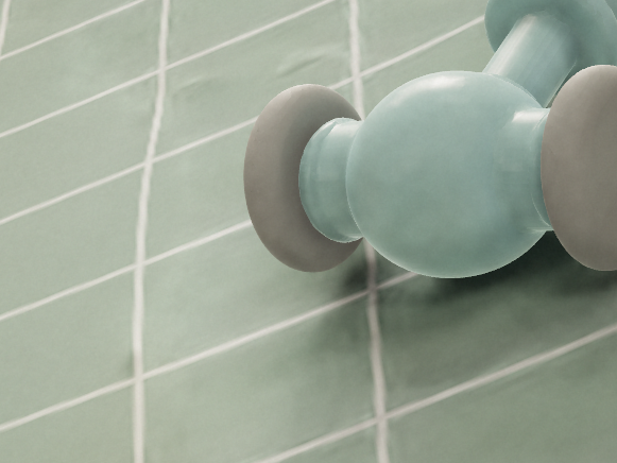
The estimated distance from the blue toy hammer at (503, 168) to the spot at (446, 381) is 1.5 in.
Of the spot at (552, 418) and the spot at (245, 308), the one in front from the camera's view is the spot at (552, 418).
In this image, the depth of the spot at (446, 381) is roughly 16.5 in.
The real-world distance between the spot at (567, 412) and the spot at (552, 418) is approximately 0.1 in.
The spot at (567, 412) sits 15.7 in from the camera.
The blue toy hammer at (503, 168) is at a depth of 16.3 in.
